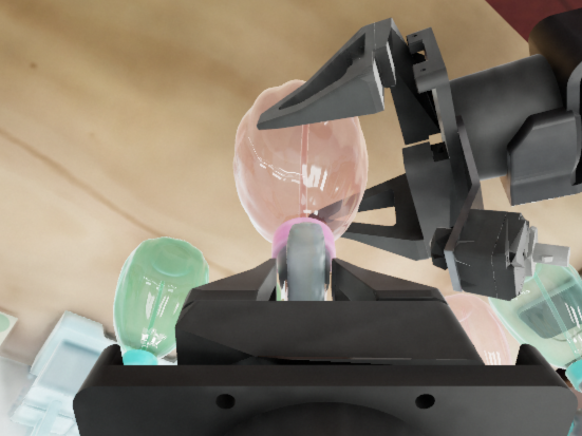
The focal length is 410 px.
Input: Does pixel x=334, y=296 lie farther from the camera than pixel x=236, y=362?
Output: Yep
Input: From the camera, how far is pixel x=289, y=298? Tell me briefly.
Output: About 16 cm.
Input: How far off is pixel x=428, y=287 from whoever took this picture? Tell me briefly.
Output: Estimated at 11 cm.
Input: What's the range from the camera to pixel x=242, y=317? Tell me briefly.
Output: Roughly 10 cm from the viewpoint.
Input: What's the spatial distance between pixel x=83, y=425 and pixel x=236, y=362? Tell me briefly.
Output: It's about 3 cm.
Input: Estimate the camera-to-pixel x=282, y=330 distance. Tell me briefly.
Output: Its depth is about 10 cm.
